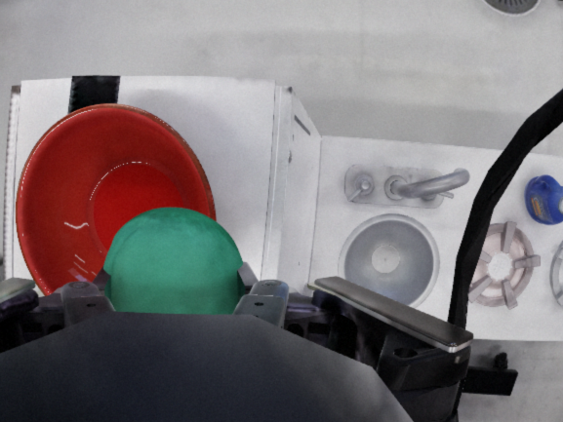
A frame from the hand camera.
Input: Pixel (377, 236) or the faucet spout at (458, 181), farther from camera?
(a) the faucet spout at (458, 181)
(b) pixel (377, 236)
Output: (b) pixel (377, 236)
Input: depth of the blue bottle at (545, 195)
(a) 54.9cm
(b) 35.8cm
Output: (a) 54.9cm
Input: What's the camera's distance to pixel (88, 267)?
(a) 31.0cm
(b) 64.9cm
Output: (a) 31.0cm
Input: Please report the distance between the lens and pixel (351, 163).
(a) 66.3cm
(b) 117.5cm
Output: (a) 66.3cm
Input: How much distance separates the camera from pixel (315, 245)?
(a) 33.4cm
(b) 138.7cm
(c) 16.4cm
(d) 68.1cm
Output: (d) 68.1cm
Input: Calculate the distance from the blue bottle at (545, 195) to the faucet spout at (458, 181).
(a) 35.9cm
(b) 18.4cm
Output: (b) 18.4cm
Input: What's the camera depth reading for pixel (427, 397)?
(a) 8.8cm
(b) 6.3cm
(c) 4.5cm
Output: (a) 8.8cm
